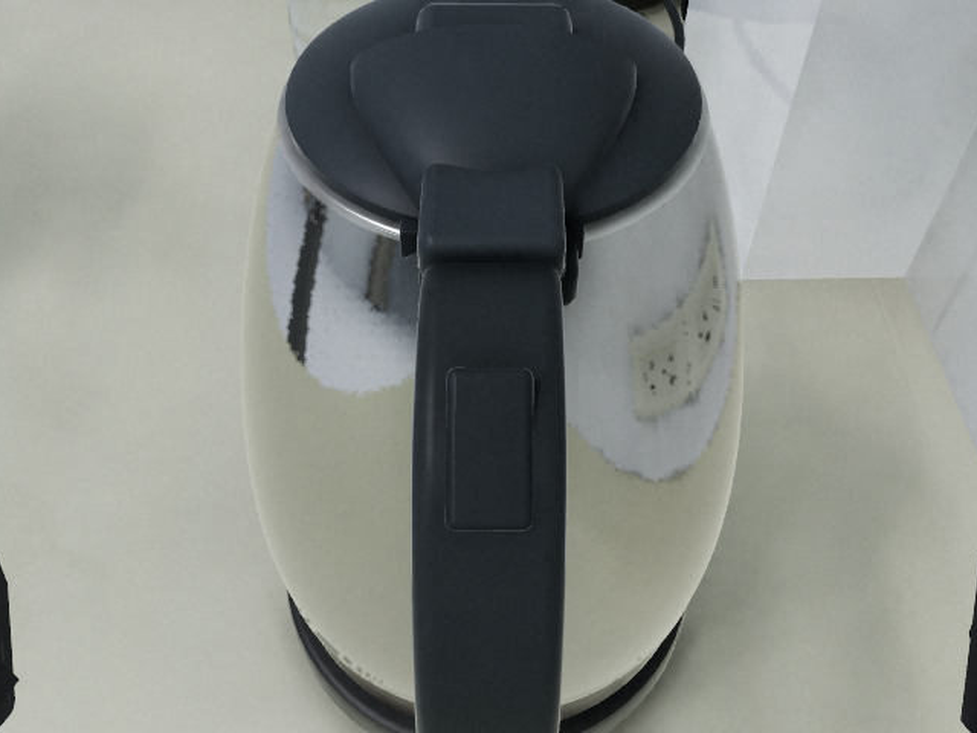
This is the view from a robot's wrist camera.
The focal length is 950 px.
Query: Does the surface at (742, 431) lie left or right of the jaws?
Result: right
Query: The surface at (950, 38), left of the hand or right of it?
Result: right
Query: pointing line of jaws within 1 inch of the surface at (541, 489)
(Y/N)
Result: Y
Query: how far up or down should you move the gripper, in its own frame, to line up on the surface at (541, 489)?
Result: down: 0.5 inches
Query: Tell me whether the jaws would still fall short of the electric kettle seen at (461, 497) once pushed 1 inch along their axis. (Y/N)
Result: Y
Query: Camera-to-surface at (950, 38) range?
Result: 15.1 inches
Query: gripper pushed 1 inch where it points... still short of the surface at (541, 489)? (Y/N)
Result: Y
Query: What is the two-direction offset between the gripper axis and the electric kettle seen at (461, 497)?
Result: left: 0.2 inches, down: 0.6 inches
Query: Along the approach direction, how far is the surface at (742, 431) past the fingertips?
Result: 13.4 inches
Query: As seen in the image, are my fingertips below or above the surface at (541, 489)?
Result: below
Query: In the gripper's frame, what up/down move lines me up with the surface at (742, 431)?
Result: down: 3.3 inches
